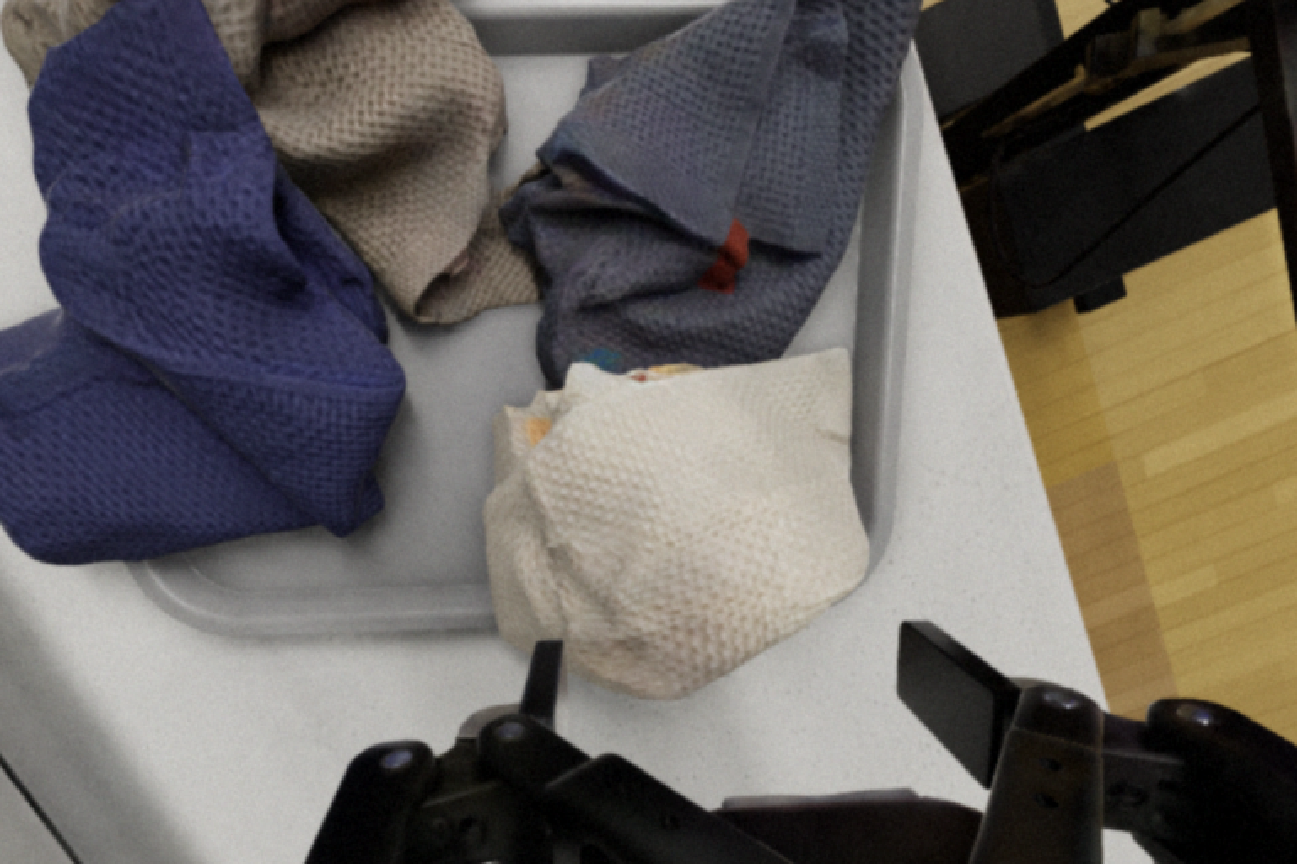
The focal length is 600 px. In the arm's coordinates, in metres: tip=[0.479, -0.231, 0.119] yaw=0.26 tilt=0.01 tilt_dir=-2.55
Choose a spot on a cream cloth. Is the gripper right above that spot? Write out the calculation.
Cream cloth: pixel (675, 485)
Spot straight below the gripper: (687, 569)
Offset right in the picture ≈ -0.002 m
Offset up in the picture ≈ 0.031 m
Picture right, in the arm's axes = (cos(yaw), sin(yaw)) = (cos(0.26), sin(0.26)) = (0.966, 0.257)
Picture up, in the arm's axes = (-sin(yaw), cos(yaw)) = (-0.257, 0.966)
Move = offset right × picture right + offset up × picture up = -0.002 × (0.966, 0.257) + 0.031 × (-0.257, 0.966) = (-0.010, 0.029) m
Goal = tip + move = (0.479, -0.231) + (-0.010, 0.029) = (0.469, -0.202) m
Length of the move = √((-0.010)² + 0.029²) = 0.031 m
Lined up (within 0.02 m)? 0.031 ≥ 0.02, so no
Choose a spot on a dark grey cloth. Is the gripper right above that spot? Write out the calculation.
Dark grey cloth: pixel (663, 235)
Spot straight below the gripper: (687, 569)
Offset right in the picture ≈ 0.001 m
Offset up in the picture ≈ 0.135 m
Picture right, in the arm's axes = (cos(yaw), sin(yaw)) = (cos(0.26), sin(0.26)) = (0.966, 0.257)
Picture up, in the arm's axes = (-sin(yaw), cos(yaw)) = (-0.257, 0.966)
Move = offset right × picture right + offset up × picture up = 0.001 × (0.966, 0.257) + 0.135 × (-0.257, 0.966) = (-0.034, 0.131) m
Goal = tip + move = (0.479, -0.231) + (-0.034, 0.131) = (0.445, -0.100) m
Length of the move = √((-0.034)² + 0.131²) = 0.135 m
Lined up (within 0.02 m)? 0.135 ≥ 0.02, so no
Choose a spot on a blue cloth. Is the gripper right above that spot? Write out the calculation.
Blue cloth: pixel (198, 280)
Spot straight below the gripper: (687, 569)
Offset right in the picture ≈ -0.192 m
Offset up in the picture ≈ 0.122 m
Picture right, in the arm's axes = (cos(yaw), sin(yaw)) = (cos(0.26), sin(0.26)) = (0.966, 0.257)
Picture up, in the arm's axes = (-sin(yaw), cos(yaw)) = (-0.257, 0.966)
Move = offset right × picture right + offset up × picture up = -0.192 × (0.966, 0.257) + 0.122 × (-0.257, 0.966) = (-0.217, 0.069) m
Goal = tip + move = (0.479, -0.231) + (-0.217, 0.069) = (0.262, -0.162) m
Length of the move = √((-0.217)² + 0.069²) = 0.228 m
Lined up (within 0.02 m)? 0.228 ≥ 0.02, so no
